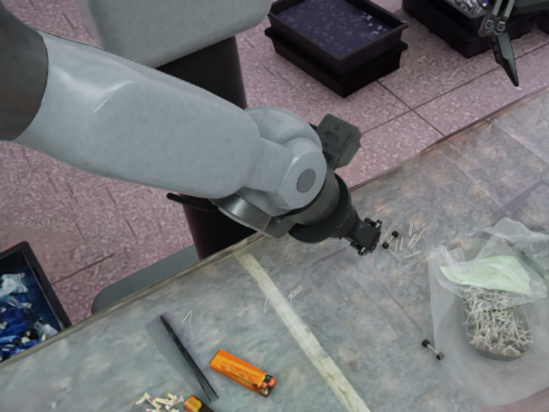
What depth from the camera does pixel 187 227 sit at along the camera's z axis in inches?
77.16

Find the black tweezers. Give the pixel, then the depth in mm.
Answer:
(170, 330), 843 mm

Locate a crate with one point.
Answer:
(416, 12)

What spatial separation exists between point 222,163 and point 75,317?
1.428 meters

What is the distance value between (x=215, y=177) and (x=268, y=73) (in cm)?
199.6

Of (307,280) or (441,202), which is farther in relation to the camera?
(441,202)

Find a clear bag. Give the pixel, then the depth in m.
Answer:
(475, 349), 0.721 m

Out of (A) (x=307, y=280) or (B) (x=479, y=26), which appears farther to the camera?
(B) (x=479, y=26)

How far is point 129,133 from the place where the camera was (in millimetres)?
415

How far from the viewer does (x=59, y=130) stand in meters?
0.393

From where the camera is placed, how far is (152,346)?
83.7 centimetres

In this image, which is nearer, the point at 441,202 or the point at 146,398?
the point at 146,398

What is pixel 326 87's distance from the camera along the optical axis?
233.4 centimetres

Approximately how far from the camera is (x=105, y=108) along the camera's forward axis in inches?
15.63

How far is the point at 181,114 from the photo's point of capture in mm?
438

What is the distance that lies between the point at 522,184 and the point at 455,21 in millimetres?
1551

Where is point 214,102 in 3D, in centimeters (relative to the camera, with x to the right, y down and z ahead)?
(-4.1, -7.2, 46.5)

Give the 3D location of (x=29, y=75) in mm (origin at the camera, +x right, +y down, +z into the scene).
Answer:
(-134, -71, 368)

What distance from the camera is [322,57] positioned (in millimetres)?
2240

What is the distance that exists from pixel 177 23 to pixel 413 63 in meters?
1.765

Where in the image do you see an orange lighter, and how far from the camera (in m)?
(257, 384), 0.776 m
